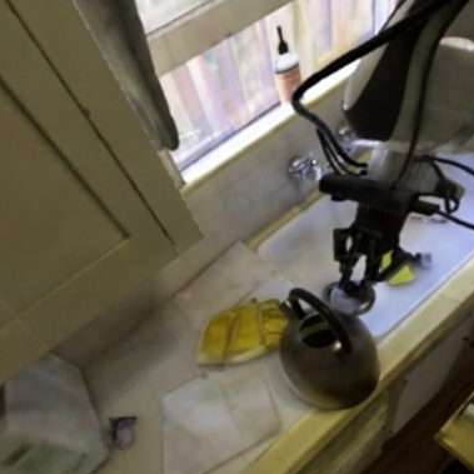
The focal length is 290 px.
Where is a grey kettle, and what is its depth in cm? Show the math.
Pixel: (347, 360)
Endpoints: (281, 334), (377, 383)
Size in pixels = √((377 - 281)² + (383 - 334)²) = 108 px
Physical size ≈ 19.4 cm
Depth = focal length · physical size / size in pixels = 290 · 19.4 / 108 = 52.1 cm
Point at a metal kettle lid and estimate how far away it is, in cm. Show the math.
Pixel: (342, 300)
Endpoints: (334, 288), (371, 307)
Size in pixels = √((371 - 334)² + (307 - 288)²) = 42 px
Physical size ≈ 7.4 cm
Depth = focal length · physical size / size in pixels = 290 · 7.4 / 42 = 51.1 cm
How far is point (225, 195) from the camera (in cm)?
82.6
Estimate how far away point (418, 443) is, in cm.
122.3
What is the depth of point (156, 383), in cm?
73.8
